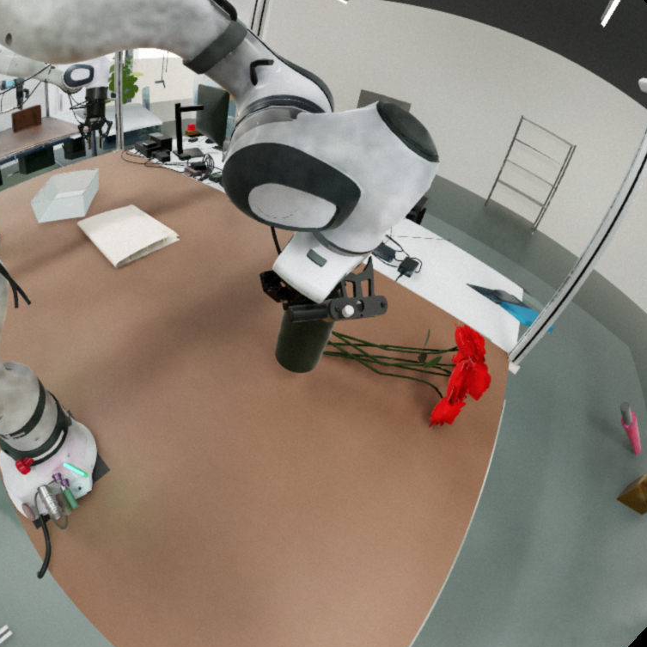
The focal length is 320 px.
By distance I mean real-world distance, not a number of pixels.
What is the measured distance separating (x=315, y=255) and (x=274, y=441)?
0.40 m

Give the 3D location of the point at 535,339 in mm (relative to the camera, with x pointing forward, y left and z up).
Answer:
(809, -636, -52)

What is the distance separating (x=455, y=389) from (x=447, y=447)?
15.3 centimetres

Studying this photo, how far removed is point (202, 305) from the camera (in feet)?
2.54

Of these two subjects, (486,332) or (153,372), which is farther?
(486,332)

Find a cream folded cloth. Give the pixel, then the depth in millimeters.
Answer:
(132, 241), 863 millimeters

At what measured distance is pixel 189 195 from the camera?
3.941 feet

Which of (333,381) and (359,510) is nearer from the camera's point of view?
(359,510)

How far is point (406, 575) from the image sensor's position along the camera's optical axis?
428 millimetres

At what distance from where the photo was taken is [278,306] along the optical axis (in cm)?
83.7

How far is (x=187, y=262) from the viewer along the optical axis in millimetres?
883

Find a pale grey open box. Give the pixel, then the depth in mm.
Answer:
[63, 200], 848 mm

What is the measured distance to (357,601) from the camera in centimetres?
38.4

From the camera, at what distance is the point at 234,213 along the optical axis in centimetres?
115.2

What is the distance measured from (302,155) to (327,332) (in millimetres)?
363

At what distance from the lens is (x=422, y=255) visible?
124.5 cm

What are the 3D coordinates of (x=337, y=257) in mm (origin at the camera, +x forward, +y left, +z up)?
(319, -14, 67)

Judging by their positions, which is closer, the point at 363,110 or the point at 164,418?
the point at 363,110

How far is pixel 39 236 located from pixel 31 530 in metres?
1.02
